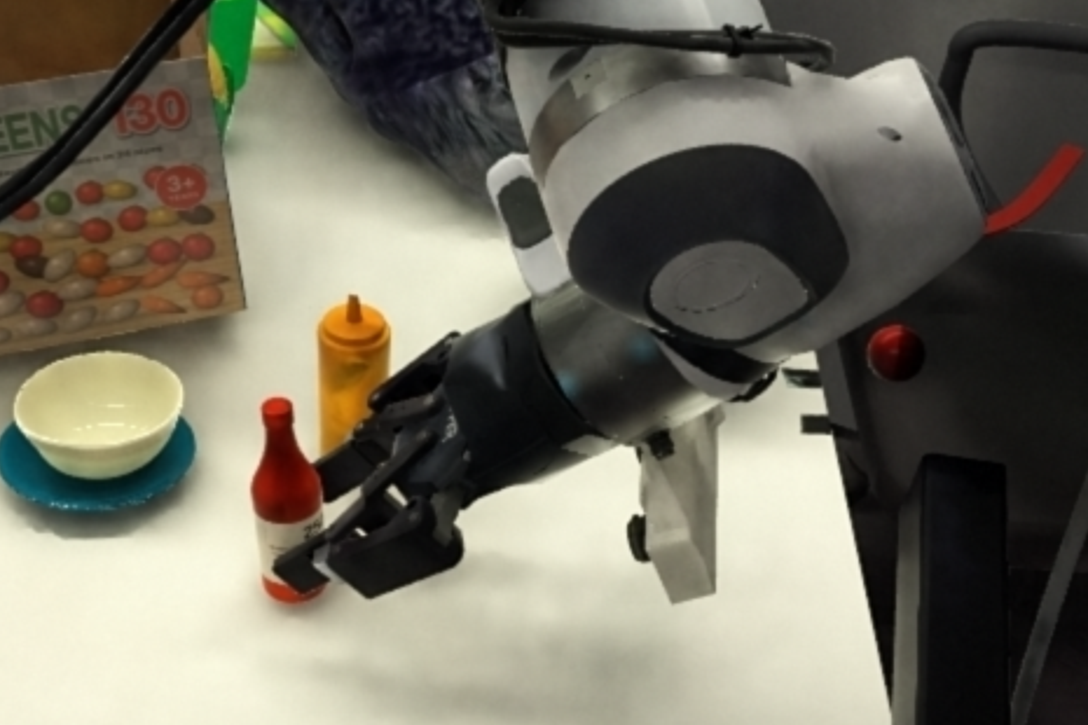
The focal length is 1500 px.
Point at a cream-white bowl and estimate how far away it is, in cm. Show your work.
Location: (108, 394)
Opposite edges: (14, 416), (177, 416)
Span in the image = 177 − 14 = 163 px
Physical span ≈ 8.0 cm
Depth = focal length × physical span / span in the image = 1500 × 8.0 / 163 = 73.6 cm
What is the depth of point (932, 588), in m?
0.33
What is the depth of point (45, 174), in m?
0.50
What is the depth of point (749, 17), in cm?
50.9
